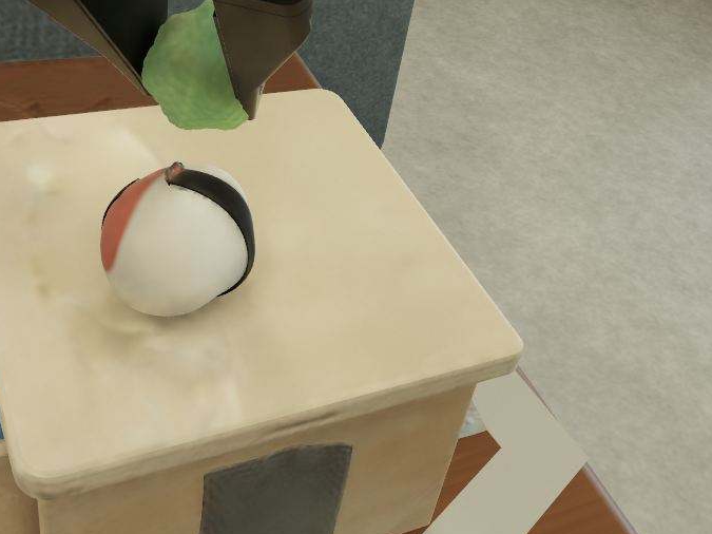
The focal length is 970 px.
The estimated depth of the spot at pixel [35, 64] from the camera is 54.7 cm.
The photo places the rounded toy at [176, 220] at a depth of 25.6 cm.
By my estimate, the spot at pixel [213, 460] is 27.6 cm from the camera.
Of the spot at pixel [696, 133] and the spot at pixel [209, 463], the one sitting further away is the spot at pixel [696, 133].
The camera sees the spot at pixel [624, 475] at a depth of 125.5 cm.
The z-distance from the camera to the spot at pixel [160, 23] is 27.1 cm.
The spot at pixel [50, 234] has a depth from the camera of 29.8 cm.
